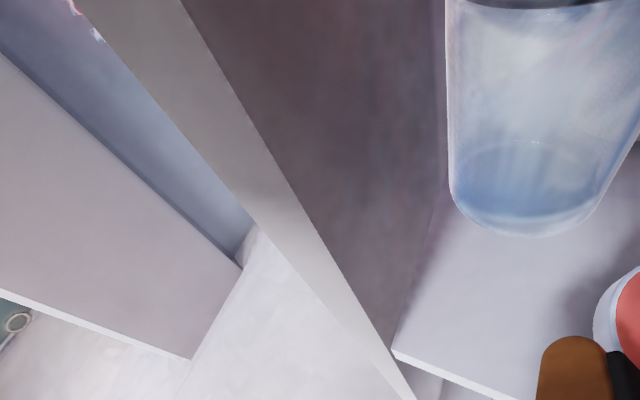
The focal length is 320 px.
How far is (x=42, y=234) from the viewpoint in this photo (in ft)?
2.242

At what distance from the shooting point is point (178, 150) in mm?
1022

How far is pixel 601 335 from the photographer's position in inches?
3.90

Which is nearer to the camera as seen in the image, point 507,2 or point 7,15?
point 507,2

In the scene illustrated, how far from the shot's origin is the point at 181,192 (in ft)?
3.466

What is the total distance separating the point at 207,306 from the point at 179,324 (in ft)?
0.365

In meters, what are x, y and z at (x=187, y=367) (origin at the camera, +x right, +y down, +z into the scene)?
(-0.448, 0.569, 1.090)

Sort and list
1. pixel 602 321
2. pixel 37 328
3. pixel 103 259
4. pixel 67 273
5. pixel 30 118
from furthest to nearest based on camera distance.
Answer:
pixel 37 328
pixel 103 259
pixel 67 273
pixel 30 118
pixel 602 321

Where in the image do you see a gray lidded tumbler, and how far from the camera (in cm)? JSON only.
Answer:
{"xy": [566, 107], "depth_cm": 8.8}

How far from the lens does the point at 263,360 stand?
1.026 metres

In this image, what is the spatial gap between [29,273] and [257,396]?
0.672m

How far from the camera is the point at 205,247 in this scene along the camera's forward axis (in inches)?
42.45

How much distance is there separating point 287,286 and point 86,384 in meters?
0.822

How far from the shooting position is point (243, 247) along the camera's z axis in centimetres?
133.7

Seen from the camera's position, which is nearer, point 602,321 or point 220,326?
point 602,321

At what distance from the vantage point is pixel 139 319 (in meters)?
0.910

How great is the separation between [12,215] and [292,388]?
2.650 feet

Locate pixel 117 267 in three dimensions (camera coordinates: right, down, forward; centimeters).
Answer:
(-52.5, 17.6, 83.1)
